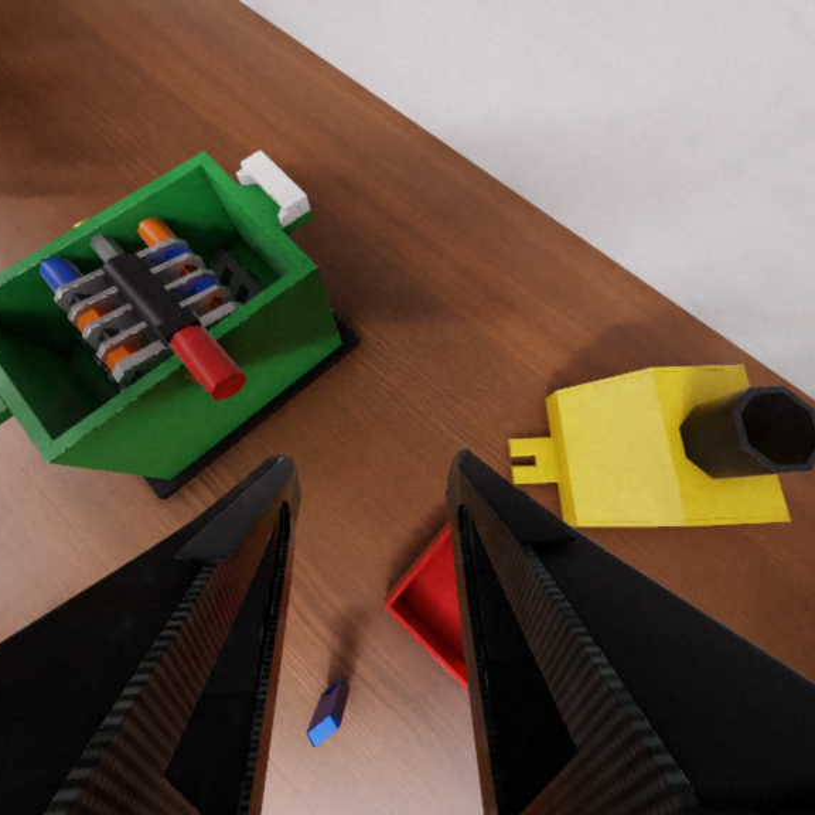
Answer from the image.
the green toy machine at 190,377 along-axis distance ahead of gripper: 4.6 in
the yellow guard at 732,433 along-axis distance ahead of gripper: 3.1 in
the point at 793,302 along-axis distance ahead of gripper: 7.4 in
the point at 705,519 along-axis distance ahead of gripper: 2.6 in
sideways offset of the yellow guard from fingertips: right: 7.6 in
